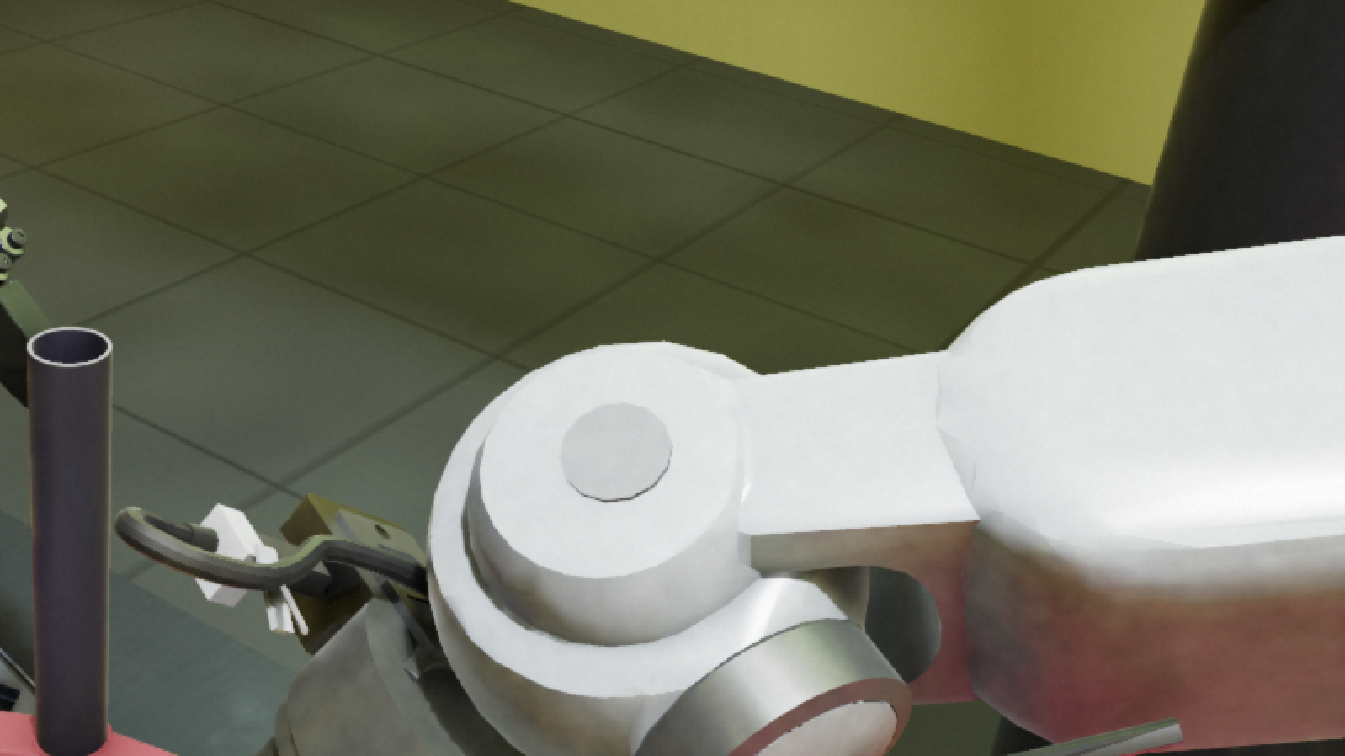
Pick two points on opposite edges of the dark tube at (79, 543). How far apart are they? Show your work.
Physical size ≈ 2.3 cm
Edges: (31, 543), (108, 543)
Size in the image = 108 − 31 = 77 px
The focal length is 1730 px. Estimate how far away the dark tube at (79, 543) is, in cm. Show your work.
Depth = focal length × physical size / size in the image = 1730 × 2.3 / 77 = 51.7 cm
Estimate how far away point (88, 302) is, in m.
2.35
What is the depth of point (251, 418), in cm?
211.5
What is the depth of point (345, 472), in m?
2.02
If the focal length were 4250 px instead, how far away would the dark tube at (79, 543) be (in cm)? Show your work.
Depth = focal length × physical size / size in the image = 4250 × 2.3 / 77 = 126.9 cm
